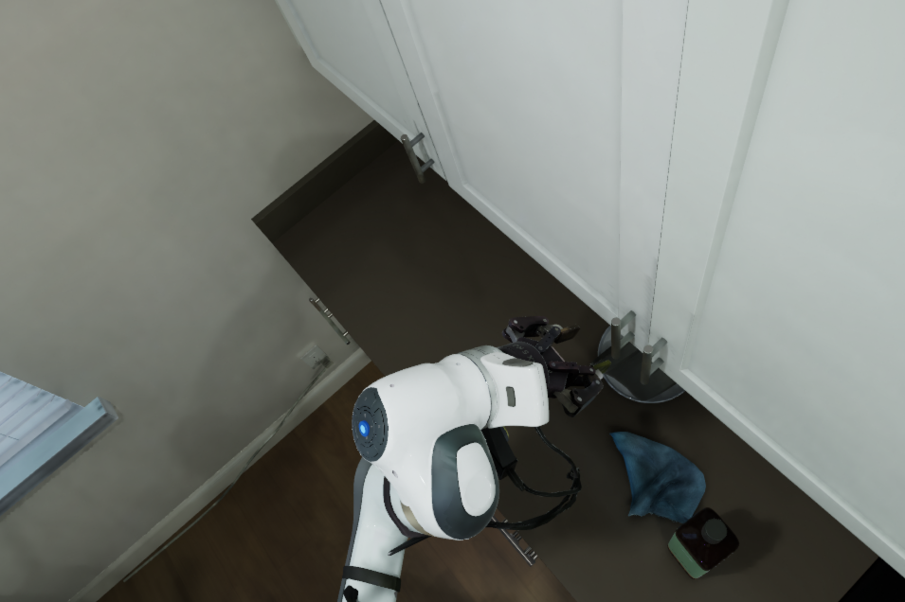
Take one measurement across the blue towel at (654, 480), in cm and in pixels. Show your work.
True size ≈ 13.4 cm
Endpoints: (649, 512), (660, 443)
Size in pixels = √((660 − 649)² + (512 − 443)²) = 70 px
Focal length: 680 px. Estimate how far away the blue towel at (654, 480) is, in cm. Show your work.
Distance from the camera = focal length × true size / size in pixels = 680 × 13.4 / 70 = 130.2 cm
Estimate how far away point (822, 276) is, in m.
0.53
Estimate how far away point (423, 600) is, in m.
2.15
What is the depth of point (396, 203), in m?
1.79
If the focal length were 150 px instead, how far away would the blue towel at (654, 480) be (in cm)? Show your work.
Distance from the camera = focal length × true size / size in pixels = 150 × 13.4 / 70 = 28.7 cm
